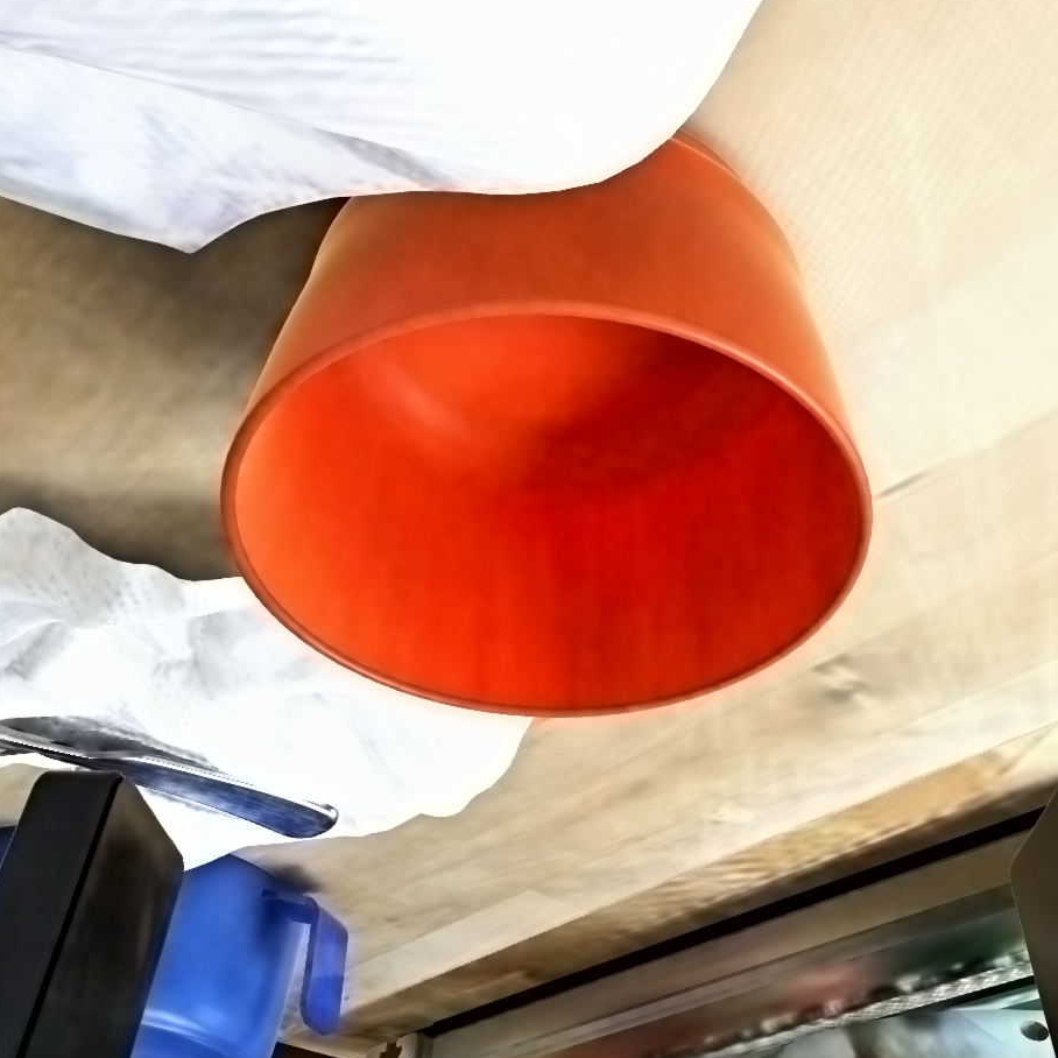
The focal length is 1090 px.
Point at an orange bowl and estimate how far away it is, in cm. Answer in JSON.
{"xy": [592, 464], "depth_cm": 17.7}
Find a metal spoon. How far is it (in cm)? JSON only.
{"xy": [304, 819], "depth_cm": 27.0}
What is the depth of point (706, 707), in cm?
24.5
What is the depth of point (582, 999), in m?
0.485
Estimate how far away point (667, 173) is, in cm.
12.5
